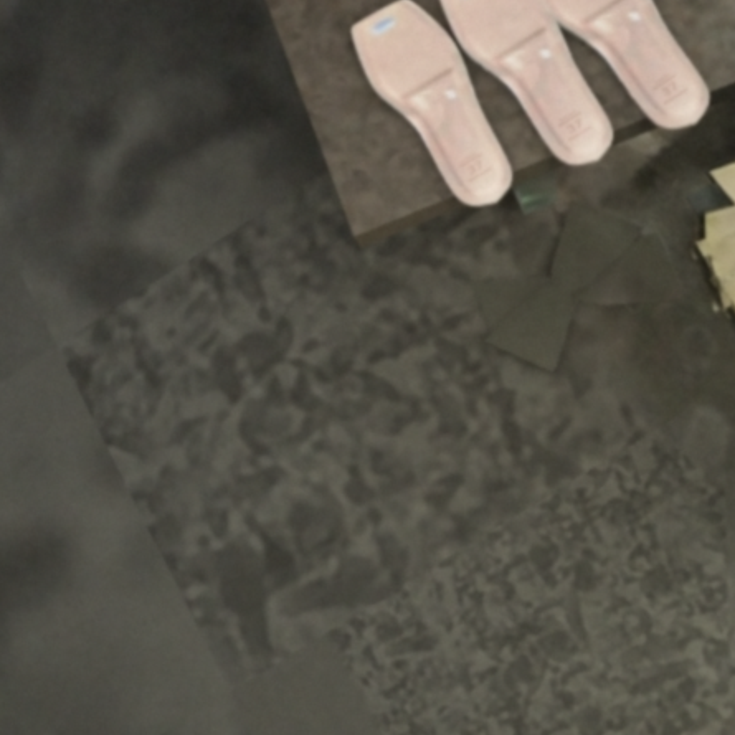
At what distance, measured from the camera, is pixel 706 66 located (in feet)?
3.284

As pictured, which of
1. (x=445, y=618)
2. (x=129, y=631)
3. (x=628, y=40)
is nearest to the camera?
(x=628, y=40)

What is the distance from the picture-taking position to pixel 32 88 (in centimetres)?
141.3

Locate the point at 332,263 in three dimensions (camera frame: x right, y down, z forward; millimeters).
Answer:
(-40, -120, 1245)

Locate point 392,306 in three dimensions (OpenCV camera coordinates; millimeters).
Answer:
(28, -69, 1213)

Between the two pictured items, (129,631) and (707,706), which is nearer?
(707,706)

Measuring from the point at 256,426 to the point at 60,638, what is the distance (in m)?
0.326

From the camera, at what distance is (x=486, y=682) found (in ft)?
3.519

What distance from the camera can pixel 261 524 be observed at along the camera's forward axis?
3.854ft

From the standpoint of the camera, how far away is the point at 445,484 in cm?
114.1

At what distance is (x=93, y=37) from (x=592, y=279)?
0.730 m

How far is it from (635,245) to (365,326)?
30.9 centimetres

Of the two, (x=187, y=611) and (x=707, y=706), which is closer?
(x=707, y=706)

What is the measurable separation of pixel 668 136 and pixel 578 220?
137 millimetres

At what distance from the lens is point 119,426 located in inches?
49.13

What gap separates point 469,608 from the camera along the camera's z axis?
1098mm

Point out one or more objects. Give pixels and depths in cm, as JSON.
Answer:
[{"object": "bare pink sole", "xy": [425, 70], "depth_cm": 105.9}]

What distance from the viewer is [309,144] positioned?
4.253 feet
